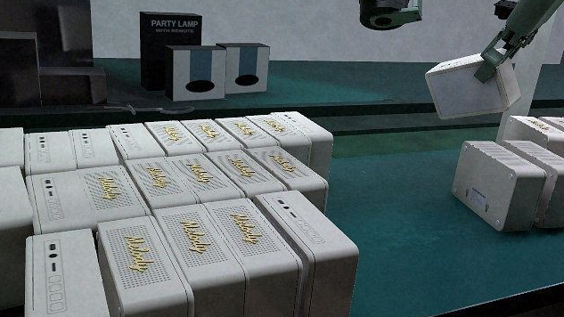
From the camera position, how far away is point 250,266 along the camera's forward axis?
415mm

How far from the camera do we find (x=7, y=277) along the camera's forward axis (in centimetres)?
46.9

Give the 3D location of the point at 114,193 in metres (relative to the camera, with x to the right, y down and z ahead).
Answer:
(-0.176, 0.037, 0.518)

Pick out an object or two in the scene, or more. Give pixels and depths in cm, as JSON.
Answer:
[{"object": "white speaker", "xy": [462, 100], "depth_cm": 88.8}]

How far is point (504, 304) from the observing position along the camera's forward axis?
1.904ft

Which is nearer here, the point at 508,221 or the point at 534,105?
the point at 508,221

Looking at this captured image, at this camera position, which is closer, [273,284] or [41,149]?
[273,284]

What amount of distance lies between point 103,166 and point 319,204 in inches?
10.32

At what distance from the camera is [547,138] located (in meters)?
0.882

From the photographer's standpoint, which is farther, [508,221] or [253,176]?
[508,221]

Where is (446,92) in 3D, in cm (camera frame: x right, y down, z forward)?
(30.5, -12.3, 90.4)

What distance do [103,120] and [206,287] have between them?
2.707ft

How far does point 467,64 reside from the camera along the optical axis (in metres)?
0.849

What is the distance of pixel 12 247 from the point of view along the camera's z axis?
0.461 m

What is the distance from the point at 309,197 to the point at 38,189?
29.8cm

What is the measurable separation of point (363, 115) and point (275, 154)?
30.64 inches

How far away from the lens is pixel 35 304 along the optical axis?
349 millimetres

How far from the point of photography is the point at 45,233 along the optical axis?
44.3cm
